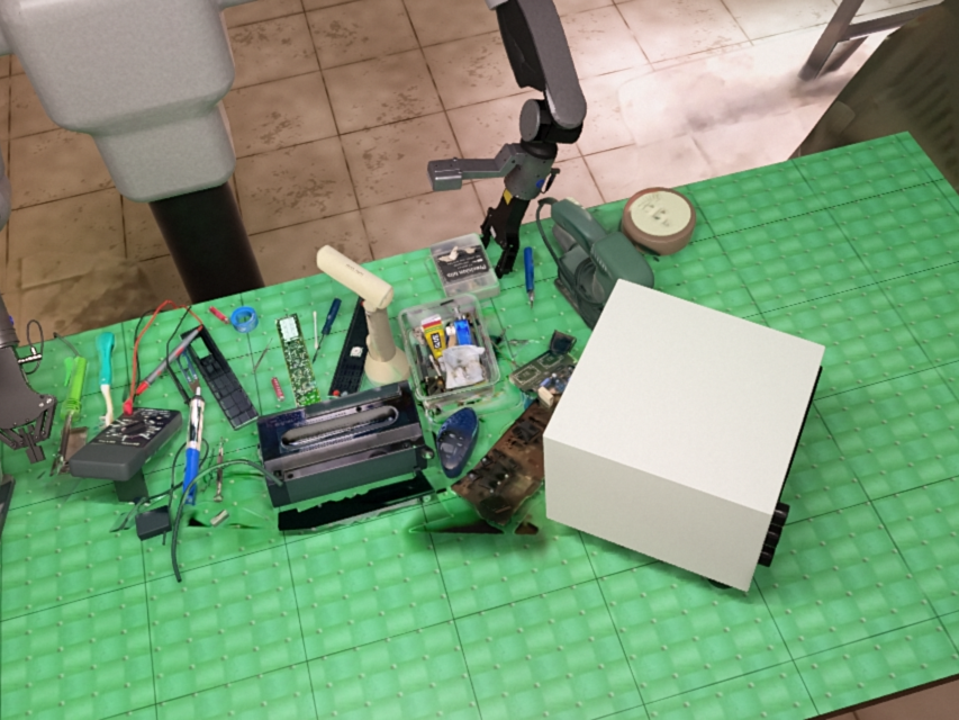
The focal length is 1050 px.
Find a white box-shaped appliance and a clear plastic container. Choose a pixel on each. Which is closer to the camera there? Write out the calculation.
White box-shaped appliance: at (704, 474), depth ≈ 112.5 cm
Clear plastic container: at (408, 317), depth ≈ 157.9 cm
Comparison: 112.5 < 157.9
Closer: white box-shaped appliance
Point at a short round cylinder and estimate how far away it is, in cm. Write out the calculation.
Position in the image: (660, 233)
Edges: (622, 215), (694, 227)
Size in pixels = √((694 − 622)² + (227 − 215)²) = 73 px
Actual size ≈ 11.4 cm
Depth = focal length × actual size ÷ size in pixels = 1050 × 11.4 ÷ 73 = 164.0 cm
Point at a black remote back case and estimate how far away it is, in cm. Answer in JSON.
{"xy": [232, 390], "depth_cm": 154.9}
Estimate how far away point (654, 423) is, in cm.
116.9
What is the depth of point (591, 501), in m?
1.238
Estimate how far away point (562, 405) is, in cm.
119.2
